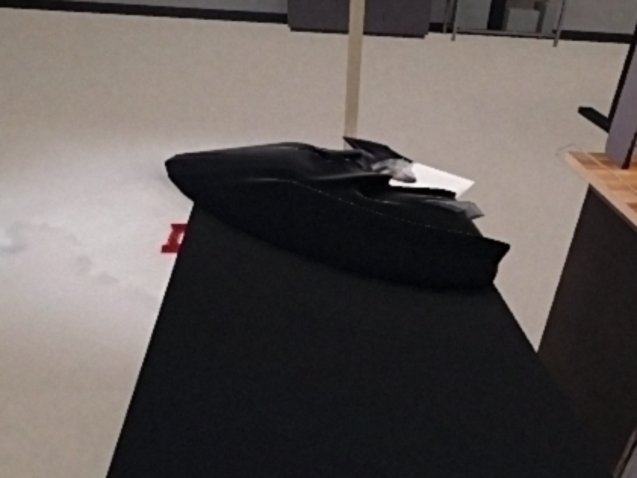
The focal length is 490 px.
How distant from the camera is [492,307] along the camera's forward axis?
15.71 inches

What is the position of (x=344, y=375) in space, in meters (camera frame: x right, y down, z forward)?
(0.018, 0.091, 0.339)

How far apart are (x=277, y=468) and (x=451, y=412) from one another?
0.111 metres

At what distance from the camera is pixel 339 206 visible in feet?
1.515

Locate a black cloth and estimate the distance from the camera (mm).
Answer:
(388, 245), 429 mm

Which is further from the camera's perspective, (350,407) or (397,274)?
(397,274)

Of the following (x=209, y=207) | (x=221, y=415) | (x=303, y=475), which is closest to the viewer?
(x=303, y=475)

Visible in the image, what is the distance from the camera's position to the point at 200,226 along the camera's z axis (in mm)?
498

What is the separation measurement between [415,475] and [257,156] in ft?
1.283

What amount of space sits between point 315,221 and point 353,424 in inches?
7.96

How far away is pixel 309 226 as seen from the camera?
0.461 metres

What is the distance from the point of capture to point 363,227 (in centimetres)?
44.4

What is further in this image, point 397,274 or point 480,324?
point 397,274

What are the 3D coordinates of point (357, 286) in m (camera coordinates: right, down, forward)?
(0.034, 0.039, 0.420)

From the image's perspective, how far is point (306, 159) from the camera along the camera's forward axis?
1.853 ft

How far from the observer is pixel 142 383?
33.4 centimetres

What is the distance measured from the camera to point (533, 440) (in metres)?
0.297

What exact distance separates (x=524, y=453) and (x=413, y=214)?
233 mm
